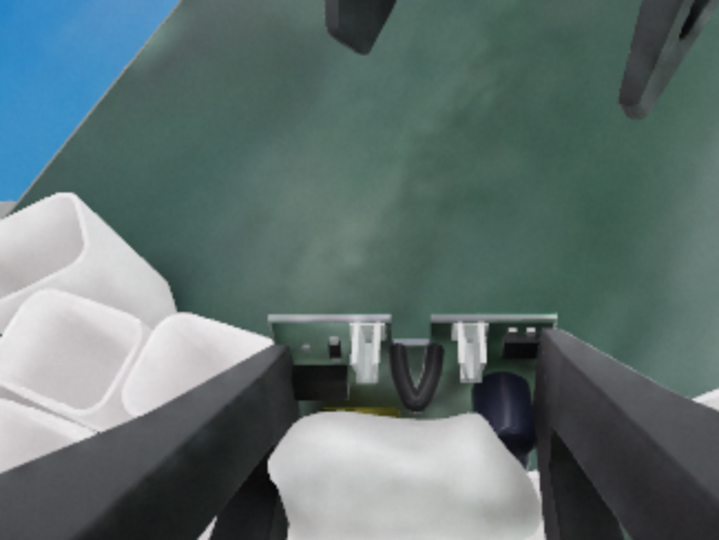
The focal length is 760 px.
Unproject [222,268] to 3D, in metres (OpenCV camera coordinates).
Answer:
(-0.049, 0.000, 0.279)

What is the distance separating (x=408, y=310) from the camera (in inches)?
9.79

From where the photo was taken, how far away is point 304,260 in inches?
10.65

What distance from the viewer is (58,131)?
59.21 inches

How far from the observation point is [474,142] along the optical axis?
10.79 inches

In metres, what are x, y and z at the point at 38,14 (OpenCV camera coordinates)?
(-0.664, -0.529, 1.697)

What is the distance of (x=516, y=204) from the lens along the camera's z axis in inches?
10.10

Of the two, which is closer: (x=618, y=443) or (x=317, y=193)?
(x=618, y=443)

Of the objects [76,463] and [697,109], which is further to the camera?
[697,109]

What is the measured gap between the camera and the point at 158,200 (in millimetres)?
303

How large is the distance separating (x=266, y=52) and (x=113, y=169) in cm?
7.9

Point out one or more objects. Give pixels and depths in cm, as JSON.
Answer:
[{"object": "empty housing", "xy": [76, 339], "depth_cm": 24.1}, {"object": "circuit board", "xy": [452, 470], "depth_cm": 8.7}]

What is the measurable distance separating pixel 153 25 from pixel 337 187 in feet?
4.680

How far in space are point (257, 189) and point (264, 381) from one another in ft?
0.696

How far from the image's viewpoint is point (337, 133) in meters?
0.294

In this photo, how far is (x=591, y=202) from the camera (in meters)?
0.249

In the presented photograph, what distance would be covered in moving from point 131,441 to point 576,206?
0.210m

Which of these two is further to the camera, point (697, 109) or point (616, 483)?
point (697, 109)
